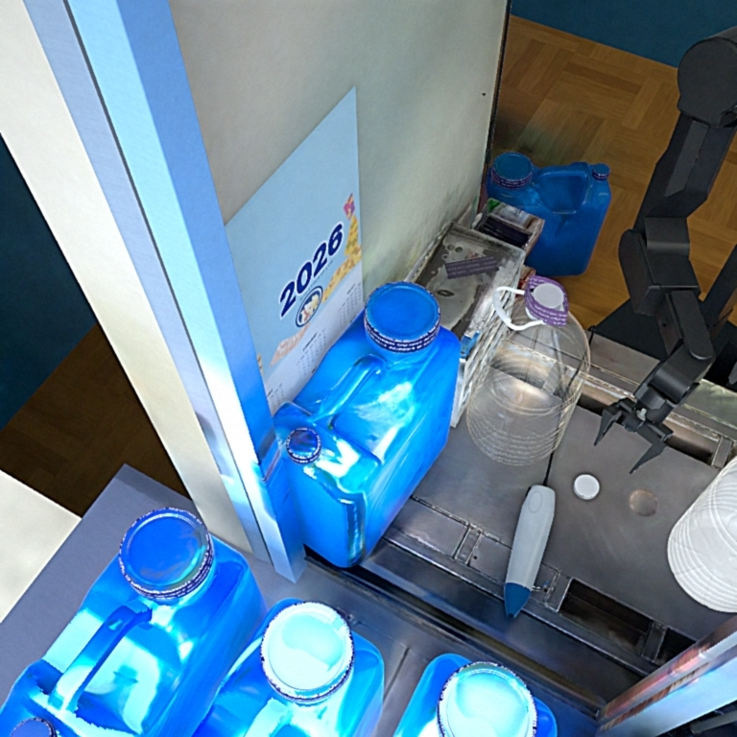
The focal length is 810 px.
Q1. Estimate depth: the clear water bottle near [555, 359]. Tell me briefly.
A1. Looks like 129cm.

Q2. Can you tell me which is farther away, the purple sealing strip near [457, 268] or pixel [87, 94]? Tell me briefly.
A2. The purple sealing strip near [457, 268] is more distant.

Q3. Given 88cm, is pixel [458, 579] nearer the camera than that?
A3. no

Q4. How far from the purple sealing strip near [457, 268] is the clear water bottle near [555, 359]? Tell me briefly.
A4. Around 30cm.

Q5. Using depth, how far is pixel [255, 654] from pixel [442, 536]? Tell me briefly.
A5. The distance is about 54cm.

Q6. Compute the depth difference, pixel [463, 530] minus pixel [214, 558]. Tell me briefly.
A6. About 41cm further away.

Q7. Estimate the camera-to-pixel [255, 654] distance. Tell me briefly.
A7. Maybe 104cm.

